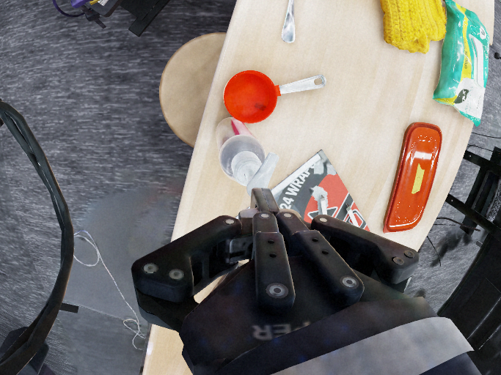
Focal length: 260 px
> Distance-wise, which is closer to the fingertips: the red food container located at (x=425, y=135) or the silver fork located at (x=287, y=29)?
Go with the silver fork.
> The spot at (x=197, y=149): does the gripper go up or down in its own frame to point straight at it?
To aim directly at the spot at (x=197, y=149), the end effector must shift, in its own frame, down.
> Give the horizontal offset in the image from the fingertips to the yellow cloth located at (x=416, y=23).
0.297 m to the right, roughly.
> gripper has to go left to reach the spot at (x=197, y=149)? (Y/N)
Y
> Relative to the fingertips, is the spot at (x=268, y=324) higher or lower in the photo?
In the photo, the spot at (x=268, y=324) appears lower than the fingertips.
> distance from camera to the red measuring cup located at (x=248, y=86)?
Maybe 0.357 m.
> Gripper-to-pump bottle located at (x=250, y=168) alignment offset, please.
That's 0.000 m to the left and 0.008 m up.
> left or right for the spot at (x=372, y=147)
For the spot at (x=372, y=147), it's right.
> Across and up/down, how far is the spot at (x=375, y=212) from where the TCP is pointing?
0.293 m to the right and 0.145 m down, roughly.
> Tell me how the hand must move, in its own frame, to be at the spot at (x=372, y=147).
In gripper coordinates, the offset from the fingertips to the spot at (x=372, y=147) is 0.250 m to the right, 0.012 m down and 0.229 m forward.
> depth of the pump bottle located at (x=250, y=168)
It's about 0.214 m away.
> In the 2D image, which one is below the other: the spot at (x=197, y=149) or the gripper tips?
In the 2D image, the gripper tips are below the spot at (x=197, y=149).
